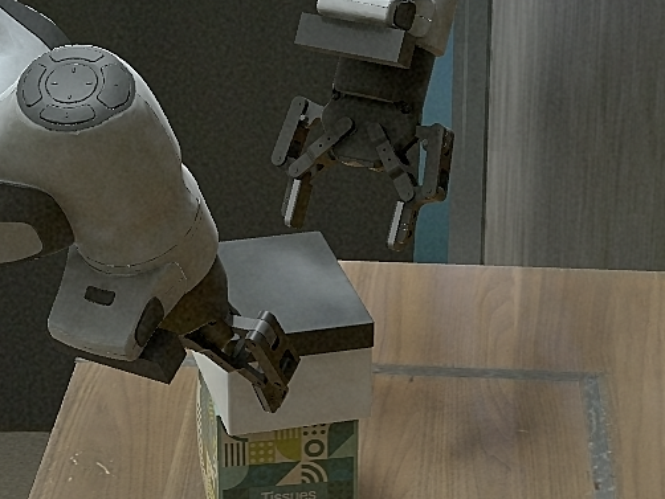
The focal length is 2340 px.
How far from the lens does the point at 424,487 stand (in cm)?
190.7

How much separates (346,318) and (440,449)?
0.284 metres

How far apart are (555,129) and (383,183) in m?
0.267

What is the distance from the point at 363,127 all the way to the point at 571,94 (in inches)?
63.36

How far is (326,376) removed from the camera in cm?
172.2

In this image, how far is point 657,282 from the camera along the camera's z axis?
224.4cm

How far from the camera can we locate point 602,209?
352.2 centimetres

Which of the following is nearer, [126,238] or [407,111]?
[126,238]

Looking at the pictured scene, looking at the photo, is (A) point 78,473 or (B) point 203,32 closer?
(A) point 78,473

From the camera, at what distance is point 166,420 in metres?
2.006

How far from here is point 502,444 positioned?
6.465ft

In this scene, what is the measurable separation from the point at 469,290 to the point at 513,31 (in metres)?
1.241

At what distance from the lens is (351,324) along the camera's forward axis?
1707 millimetres

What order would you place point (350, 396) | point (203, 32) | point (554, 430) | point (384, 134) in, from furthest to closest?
1. point (203, 32)
2. point (554, 430)
3. point (384, 134)
4. point (350, 396)

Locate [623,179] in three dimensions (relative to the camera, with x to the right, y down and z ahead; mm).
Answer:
(433, -105, 3498)

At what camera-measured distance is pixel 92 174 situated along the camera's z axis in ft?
4.660

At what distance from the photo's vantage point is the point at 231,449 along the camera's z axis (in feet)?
5.794

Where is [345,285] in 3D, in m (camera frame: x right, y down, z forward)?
(0.009, 0.027, 1.765)

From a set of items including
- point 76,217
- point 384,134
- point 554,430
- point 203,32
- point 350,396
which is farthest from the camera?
point 203,32

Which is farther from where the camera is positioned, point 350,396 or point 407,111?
point 407,111

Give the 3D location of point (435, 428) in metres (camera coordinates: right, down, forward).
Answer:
(0.087, 0.152, 1.994)

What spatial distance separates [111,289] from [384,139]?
41.8 cm

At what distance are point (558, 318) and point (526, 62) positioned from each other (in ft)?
4.262
